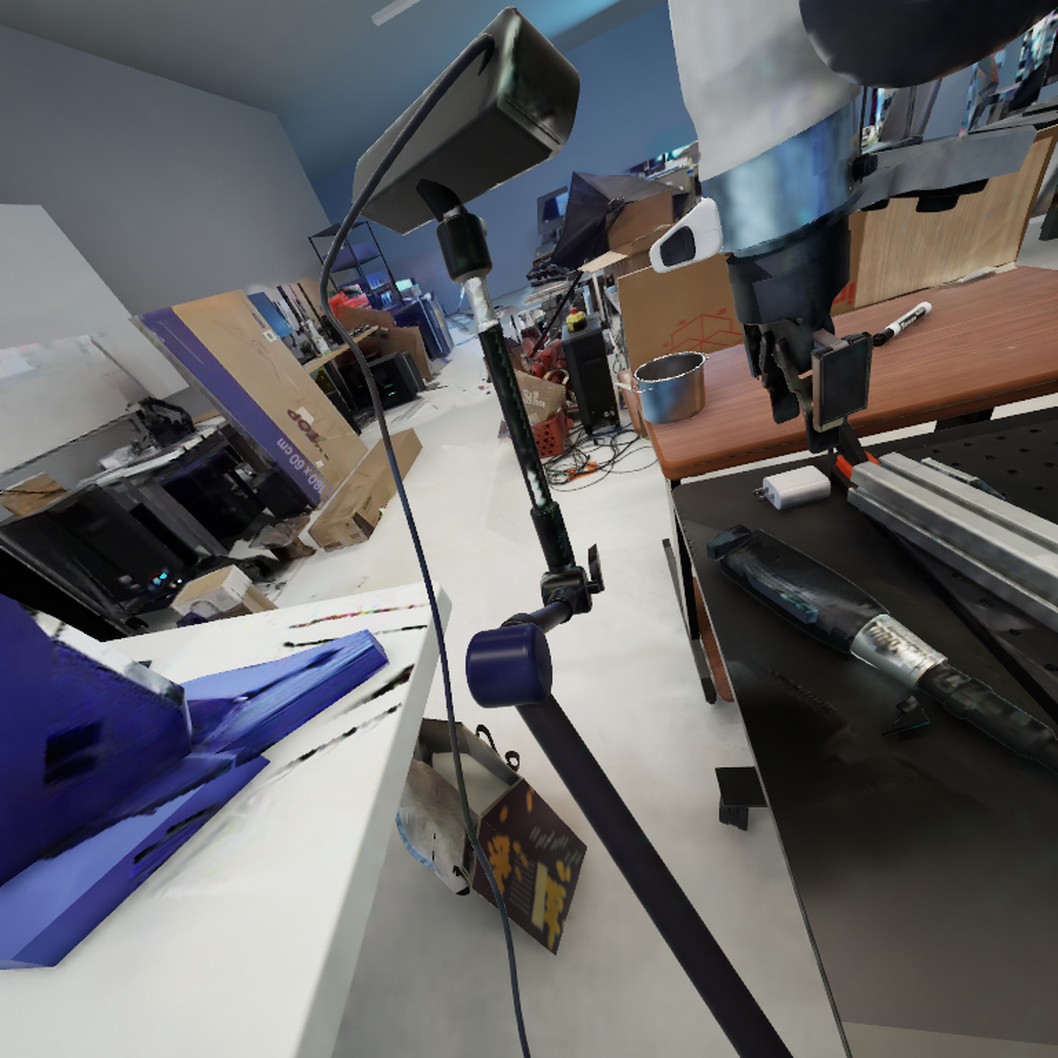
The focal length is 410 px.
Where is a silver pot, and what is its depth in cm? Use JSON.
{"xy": [679, 385], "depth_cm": 55.4}
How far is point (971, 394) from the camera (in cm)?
43.9
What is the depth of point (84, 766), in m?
0.252
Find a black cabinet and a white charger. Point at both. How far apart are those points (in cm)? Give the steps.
Black cabinet: pixel (576, 351), depth ≈ 204.4 cm
White charger: pixel (799, 489), depth ≈ 40.5 cm
Difference across the image ≈ 84.9 cm
Depth difference = 204.4 − 40.5 = 163.9 cm
Straight-line distance = √(difference across the image² + depth difference²) = √(84.9² + 163.9²) = 184.6 cm
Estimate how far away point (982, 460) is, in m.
0.373
